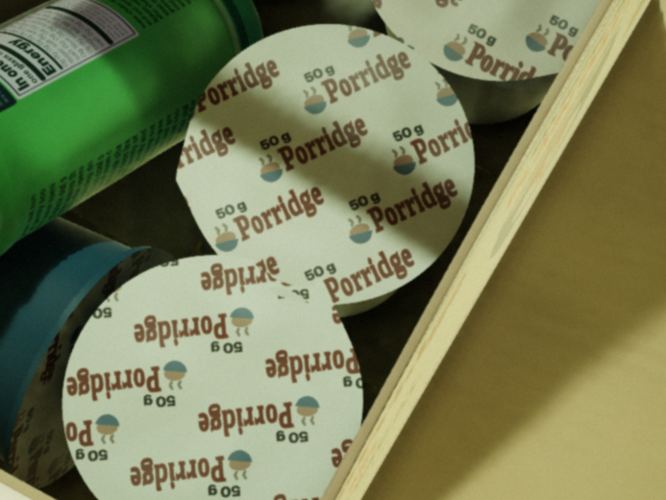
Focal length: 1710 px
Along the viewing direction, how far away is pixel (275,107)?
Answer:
about 56 cm
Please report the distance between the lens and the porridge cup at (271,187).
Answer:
about 55 cm
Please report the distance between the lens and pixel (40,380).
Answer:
about 55 cm
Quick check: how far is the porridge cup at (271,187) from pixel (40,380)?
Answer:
about 10 cm
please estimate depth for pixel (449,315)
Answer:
about 52 cm
